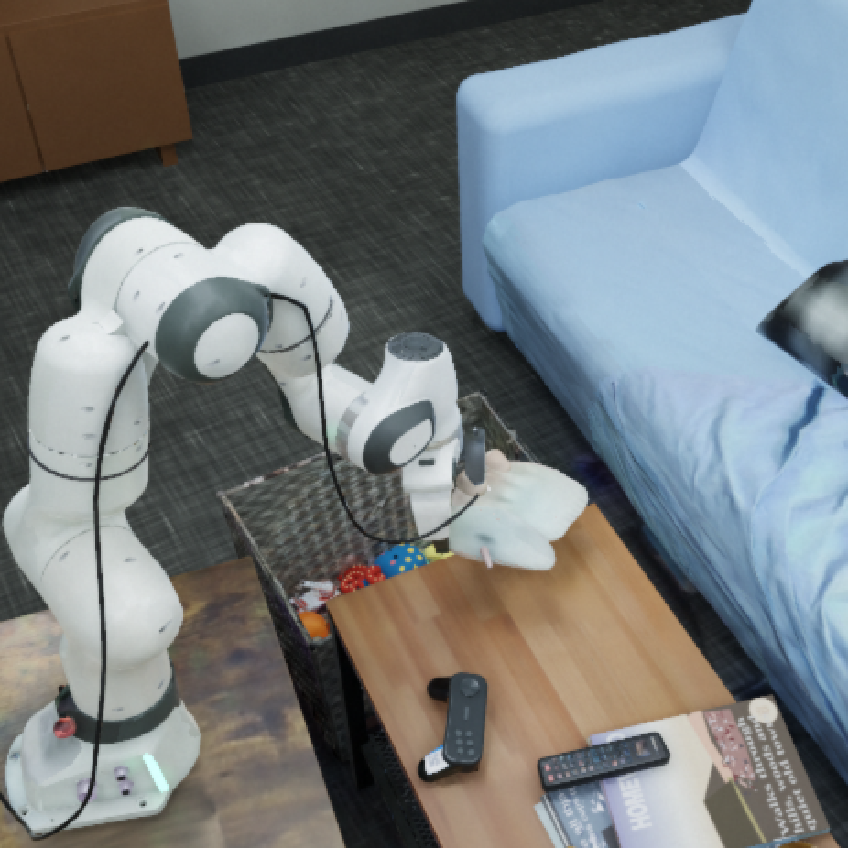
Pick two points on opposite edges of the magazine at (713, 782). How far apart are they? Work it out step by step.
True size ≈ 26.5 cm
Edge pixels: (608, 807), (802, 762)
Size in the image = √((802 − 608)² + (807 − 762)²) = 199 px
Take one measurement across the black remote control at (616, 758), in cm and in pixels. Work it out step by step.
True size ≈ 17.2 cm
Edge pixels: (538, 777), (666, 747)
Size in the image = √((666 − 538)² + (777 − 747)²) = 131 px
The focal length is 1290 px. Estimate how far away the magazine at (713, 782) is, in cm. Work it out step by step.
Depth = focal length × true size / size in the image = 1290 × 26.5 / 199 = 171.8 cm
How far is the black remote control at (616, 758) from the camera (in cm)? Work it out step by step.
Depth = focal length × true size / size in the image = 1290 × 17.2 / 131 = 169.4 cm
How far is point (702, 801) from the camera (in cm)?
165.1
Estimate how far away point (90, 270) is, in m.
1.224
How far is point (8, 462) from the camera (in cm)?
273.7
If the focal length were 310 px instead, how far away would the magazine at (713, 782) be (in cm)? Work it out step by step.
Depth = focal length × true size / size in the image = 310 × 26.5 / 199 = 41.3 cm
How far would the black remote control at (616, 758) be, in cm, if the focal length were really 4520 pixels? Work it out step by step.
Depth = focal length × true size / size in the image = 4520 × 17.2 / 131 = 593.5 cm
